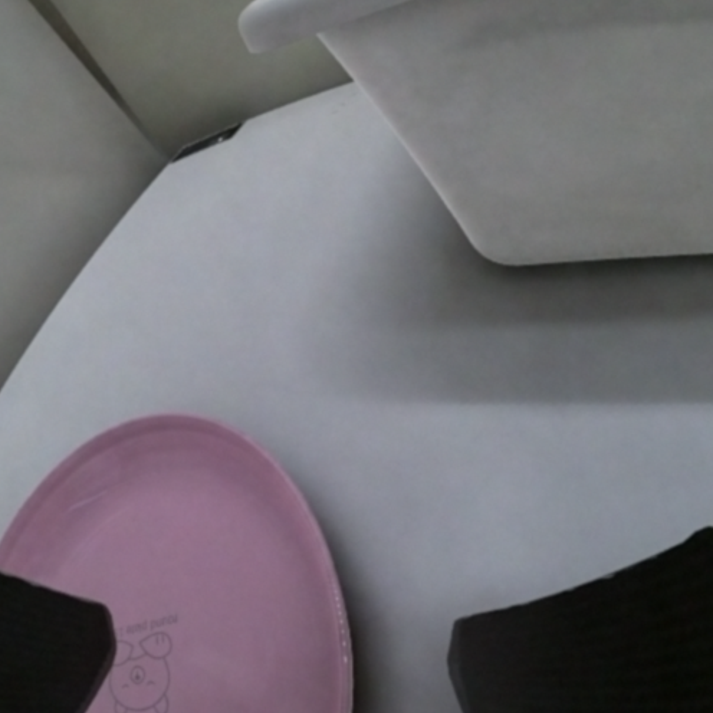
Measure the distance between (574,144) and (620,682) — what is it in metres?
0.133

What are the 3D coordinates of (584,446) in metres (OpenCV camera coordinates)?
(0.068, 0.027, 0.134)

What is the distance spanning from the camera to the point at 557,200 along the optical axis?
5.66 inches

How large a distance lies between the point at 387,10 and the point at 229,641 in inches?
7.51

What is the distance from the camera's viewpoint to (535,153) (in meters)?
0.129

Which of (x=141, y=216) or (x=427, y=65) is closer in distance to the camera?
(x=427, y=65)

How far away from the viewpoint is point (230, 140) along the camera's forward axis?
46.5 centimetres

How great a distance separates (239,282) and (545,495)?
0.678ft

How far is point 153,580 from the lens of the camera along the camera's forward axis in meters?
0.167

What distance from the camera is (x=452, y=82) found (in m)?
0.115

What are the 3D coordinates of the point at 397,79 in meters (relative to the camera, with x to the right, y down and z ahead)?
(0.012, -0.076, 0.119)

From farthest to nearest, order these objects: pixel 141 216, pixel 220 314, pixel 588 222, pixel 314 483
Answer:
pixel 141 216 → pixel 220 314 → pixel 314 483 → pixel 588 222

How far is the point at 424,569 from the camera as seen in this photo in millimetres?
134

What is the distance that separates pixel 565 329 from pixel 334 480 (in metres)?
0.096

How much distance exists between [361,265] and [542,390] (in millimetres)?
114

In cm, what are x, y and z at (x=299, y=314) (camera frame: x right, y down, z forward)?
(-2.7, -2.0, 23.1)

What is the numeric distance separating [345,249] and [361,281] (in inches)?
1.18

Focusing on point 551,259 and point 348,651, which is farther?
point 551,259

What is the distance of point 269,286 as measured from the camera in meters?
0.257

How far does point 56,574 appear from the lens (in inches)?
7.34

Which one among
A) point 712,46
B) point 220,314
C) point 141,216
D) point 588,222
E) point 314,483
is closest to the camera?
point 712,46

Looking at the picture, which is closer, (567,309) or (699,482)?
(699,482)

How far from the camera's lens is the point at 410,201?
0.247 meters
